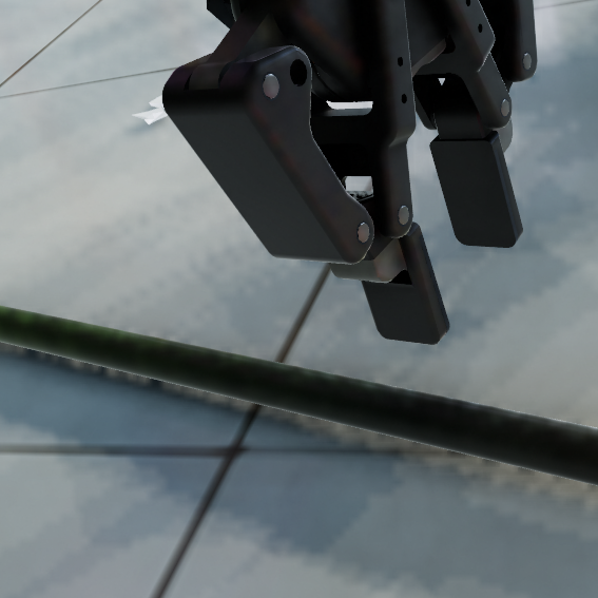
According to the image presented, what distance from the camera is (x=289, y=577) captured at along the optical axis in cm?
33.4

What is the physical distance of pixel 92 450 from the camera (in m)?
0.423

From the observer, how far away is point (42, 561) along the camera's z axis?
1.238 feet

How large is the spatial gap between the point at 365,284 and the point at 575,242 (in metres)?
0.176

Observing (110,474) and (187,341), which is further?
(187,341)

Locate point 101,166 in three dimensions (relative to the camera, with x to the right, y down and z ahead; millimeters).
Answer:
(-127, -85, 671)

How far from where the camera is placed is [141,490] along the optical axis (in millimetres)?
393

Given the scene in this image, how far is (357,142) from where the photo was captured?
264 millimetres

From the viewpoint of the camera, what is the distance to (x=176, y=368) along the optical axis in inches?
16.66

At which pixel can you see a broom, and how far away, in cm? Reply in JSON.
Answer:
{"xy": [540, 438], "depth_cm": 32.2}

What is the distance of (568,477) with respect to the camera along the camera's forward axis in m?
0.319

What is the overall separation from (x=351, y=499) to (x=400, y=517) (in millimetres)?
21

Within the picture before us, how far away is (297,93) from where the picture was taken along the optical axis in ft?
0.760

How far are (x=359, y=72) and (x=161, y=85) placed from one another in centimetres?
52.9

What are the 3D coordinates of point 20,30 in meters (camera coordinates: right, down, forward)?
(-0.271, -0.262, 1.019)

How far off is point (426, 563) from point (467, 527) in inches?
0.72

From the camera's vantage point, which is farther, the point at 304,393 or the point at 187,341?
the point at 187,341

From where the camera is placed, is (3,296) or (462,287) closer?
(462,287)
